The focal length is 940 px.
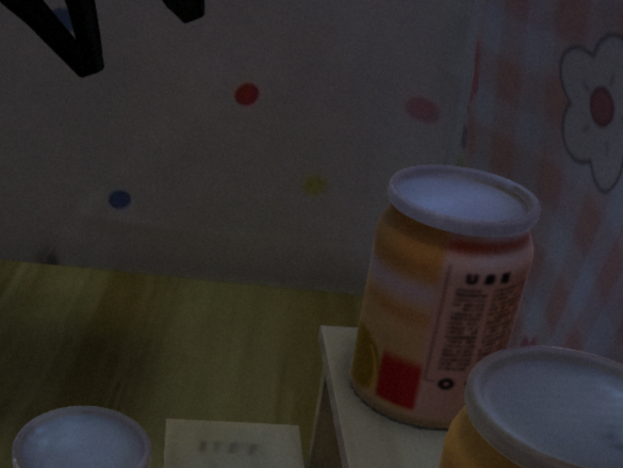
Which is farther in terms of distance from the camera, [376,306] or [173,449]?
[173,449]

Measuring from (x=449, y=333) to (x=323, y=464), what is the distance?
4.93 inches

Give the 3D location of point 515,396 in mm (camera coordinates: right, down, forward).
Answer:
(55, 44, 256)

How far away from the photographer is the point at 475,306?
368mm

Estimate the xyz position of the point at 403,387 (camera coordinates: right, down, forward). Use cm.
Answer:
(3.7, 6.3, 38.6)

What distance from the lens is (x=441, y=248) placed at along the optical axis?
362mm

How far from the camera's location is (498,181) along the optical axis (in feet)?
1.314

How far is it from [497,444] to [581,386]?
42 millimetres

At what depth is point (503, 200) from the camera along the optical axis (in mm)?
385

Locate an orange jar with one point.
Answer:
(415, 299)

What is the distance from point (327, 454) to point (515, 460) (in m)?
0.235

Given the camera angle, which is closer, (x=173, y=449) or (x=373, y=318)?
(x=373, y=318)

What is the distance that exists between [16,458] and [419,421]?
16.9cm

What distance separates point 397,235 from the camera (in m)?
0.372

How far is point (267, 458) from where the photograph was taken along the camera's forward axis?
454mm

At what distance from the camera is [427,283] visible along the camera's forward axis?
14.39 inches

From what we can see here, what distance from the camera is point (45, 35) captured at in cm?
44.9

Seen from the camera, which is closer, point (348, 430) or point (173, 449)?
point (348, 430)
